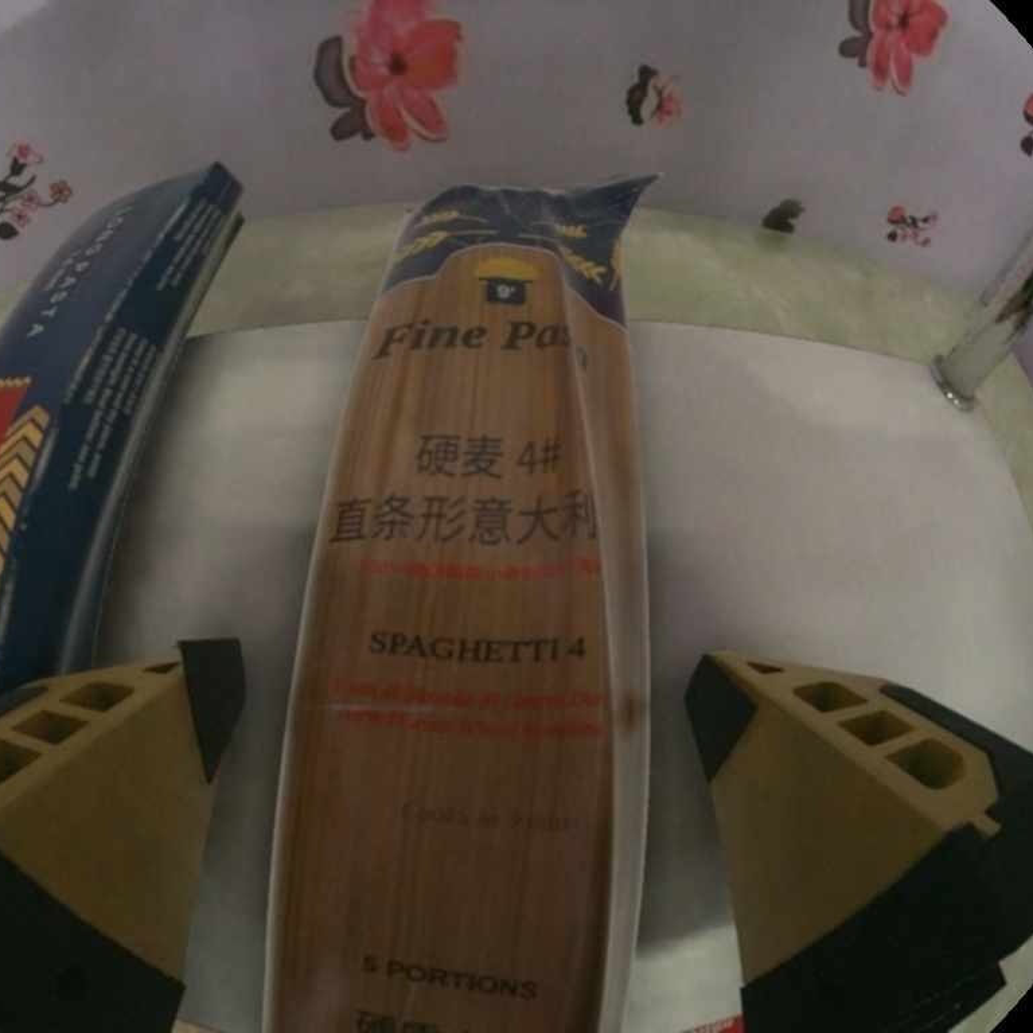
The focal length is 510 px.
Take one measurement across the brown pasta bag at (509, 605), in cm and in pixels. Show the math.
True span ~ 6.7 cm
Edge pixels: (305, 594), (648, 613)
Apparent span = sqrt((648 - 305)**2 + (613 - 594)**2) = 344 px
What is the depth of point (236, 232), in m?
0.155
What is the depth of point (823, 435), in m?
0.127
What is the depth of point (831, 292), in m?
0.273
